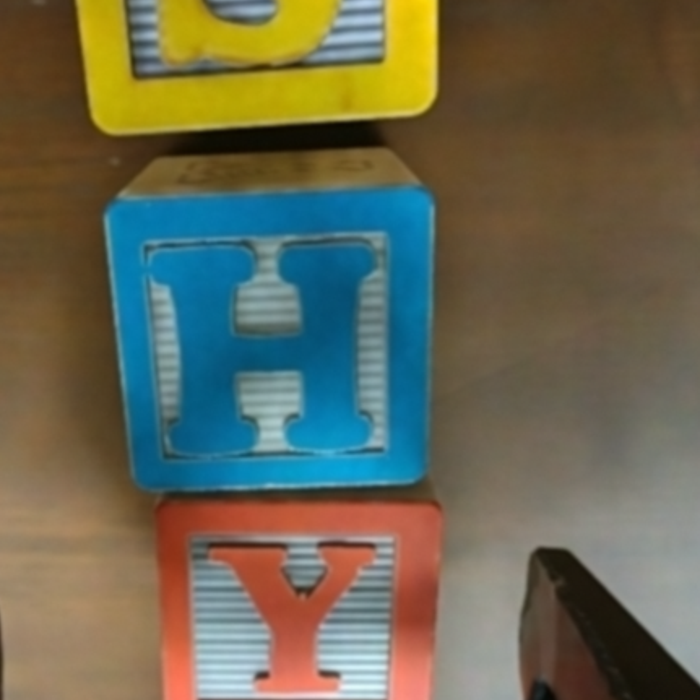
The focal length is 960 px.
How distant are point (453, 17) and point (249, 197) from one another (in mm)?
40

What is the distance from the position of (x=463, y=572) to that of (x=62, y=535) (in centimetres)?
5.6

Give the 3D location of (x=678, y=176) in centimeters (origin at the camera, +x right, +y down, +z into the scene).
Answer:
(3.8, -2.0, 12.0)

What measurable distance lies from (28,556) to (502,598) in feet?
0.220

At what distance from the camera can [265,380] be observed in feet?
0.306

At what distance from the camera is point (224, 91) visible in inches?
3.29

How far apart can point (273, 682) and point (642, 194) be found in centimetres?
7.2

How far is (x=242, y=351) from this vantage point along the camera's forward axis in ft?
0.299

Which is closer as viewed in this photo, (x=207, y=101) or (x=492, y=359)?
(x=207, y=101)

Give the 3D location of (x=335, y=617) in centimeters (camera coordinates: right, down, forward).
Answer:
(-0.2, 2.9, 10.2)

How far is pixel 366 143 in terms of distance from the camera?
11.6cm

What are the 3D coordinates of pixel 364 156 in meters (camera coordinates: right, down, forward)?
(0.001, -0.021, 0.107)

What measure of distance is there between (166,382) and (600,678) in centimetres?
4.7

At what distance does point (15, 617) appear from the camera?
0.435 ft

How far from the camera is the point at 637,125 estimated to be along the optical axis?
11.8 cm

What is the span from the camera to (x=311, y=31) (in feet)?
0.272

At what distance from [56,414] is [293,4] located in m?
0.065

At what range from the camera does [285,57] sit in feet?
0.273

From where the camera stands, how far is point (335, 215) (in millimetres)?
88
